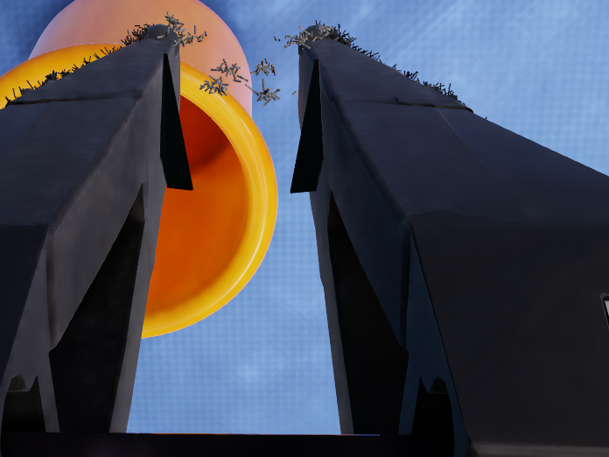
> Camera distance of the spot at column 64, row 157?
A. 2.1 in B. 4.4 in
B
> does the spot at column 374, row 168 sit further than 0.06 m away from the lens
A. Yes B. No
A
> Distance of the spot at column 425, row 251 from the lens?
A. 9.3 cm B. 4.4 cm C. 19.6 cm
A
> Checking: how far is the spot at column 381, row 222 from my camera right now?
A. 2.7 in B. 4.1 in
B
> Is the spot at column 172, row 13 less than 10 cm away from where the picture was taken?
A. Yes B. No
B
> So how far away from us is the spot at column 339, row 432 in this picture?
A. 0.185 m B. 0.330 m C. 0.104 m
B
